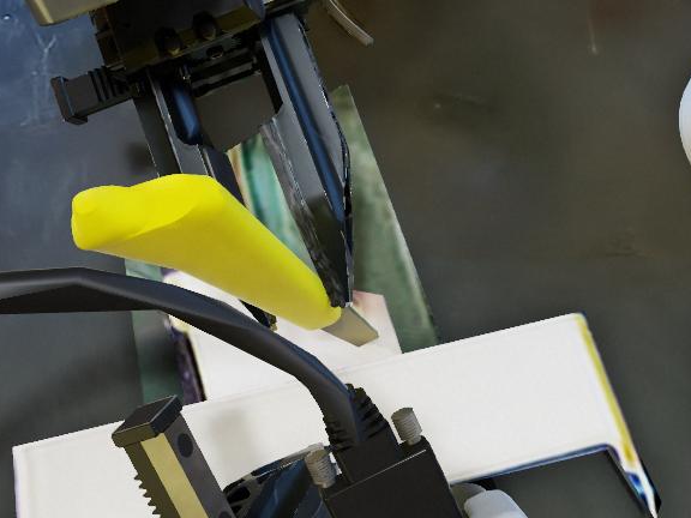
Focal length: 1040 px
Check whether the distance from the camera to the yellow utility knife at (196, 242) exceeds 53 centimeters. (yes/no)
No
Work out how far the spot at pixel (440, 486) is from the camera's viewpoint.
19.3 centimeters
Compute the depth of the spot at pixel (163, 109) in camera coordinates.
27.1 centimeters
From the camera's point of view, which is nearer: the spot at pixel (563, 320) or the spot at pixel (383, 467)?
The spot at pixel (383, 467)
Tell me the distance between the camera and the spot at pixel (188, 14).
25.3 centimeters
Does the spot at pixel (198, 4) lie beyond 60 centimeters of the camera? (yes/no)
No
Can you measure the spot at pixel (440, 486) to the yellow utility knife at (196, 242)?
6.9 centimeters
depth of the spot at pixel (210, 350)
33.6 centimeters
